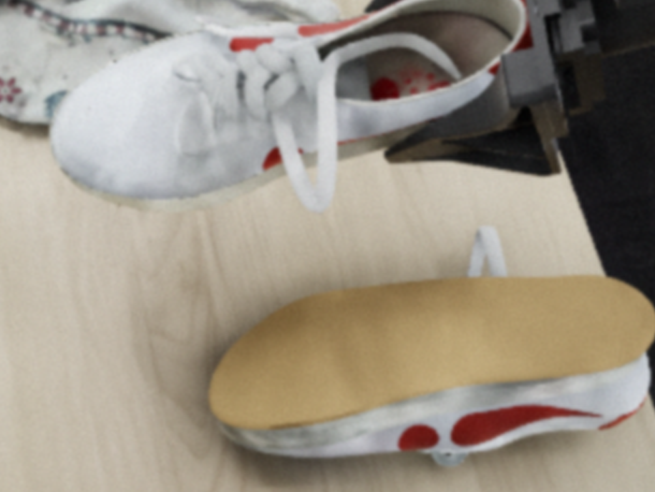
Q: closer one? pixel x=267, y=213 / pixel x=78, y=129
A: Pixel x=78, y=129.
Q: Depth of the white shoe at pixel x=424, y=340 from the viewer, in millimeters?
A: 496 mm.
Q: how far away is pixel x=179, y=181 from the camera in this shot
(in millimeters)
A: 434 mm.
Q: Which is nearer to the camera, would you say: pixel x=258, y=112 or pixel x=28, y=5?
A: Pixel x=258, y=112.
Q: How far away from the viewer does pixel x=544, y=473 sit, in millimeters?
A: 536 mm.
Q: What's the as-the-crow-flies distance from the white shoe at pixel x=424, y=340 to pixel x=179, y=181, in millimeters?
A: 158 mm.
